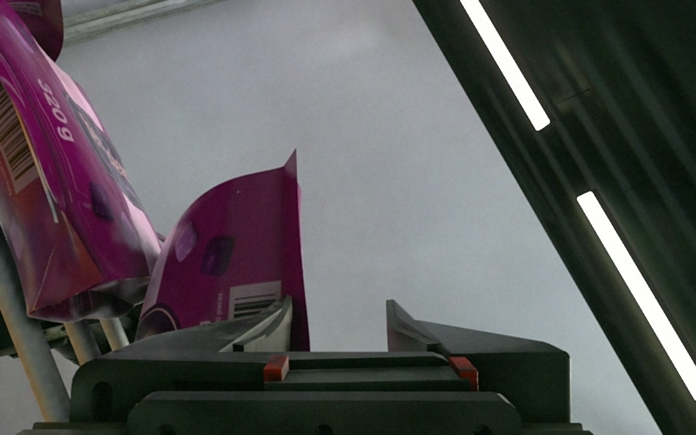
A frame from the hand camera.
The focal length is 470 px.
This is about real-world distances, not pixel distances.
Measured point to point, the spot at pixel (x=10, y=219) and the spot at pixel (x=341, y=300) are 571 mm apart.
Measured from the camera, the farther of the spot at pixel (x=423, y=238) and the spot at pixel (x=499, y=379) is the spot at pixel (x=423, y=238).
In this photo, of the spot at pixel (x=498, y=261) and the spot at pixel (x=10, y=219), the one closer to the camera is the spot at pixel (x=10, y=219).
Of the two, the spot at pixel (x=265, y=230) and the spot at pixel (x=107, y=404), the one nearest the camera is the spot at pixel (x=107, y=404).
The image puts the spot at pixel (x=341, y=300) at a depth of 722 mm.
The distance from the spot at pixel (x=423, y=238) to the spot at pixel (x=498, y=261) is 133 mm.
